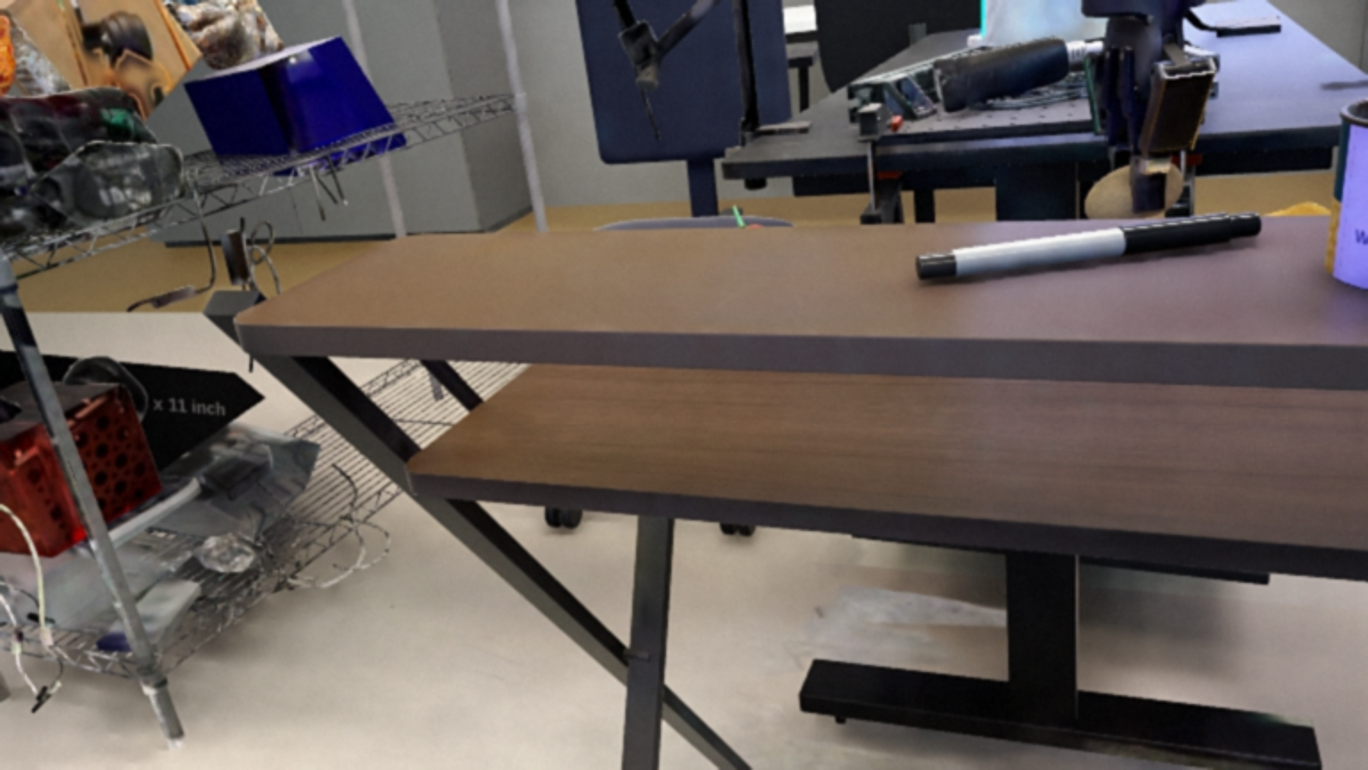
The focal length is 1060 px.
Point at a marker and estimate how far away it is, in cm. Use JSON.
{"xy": [1026, 250], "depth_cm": 41.7}
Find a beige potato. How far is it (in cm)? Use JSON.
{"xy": [1105, 204], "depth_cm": 71.0}
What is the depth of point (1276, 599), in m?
1.533
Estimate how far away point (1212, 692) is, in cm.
137.5
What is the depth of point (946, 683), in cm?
133.9
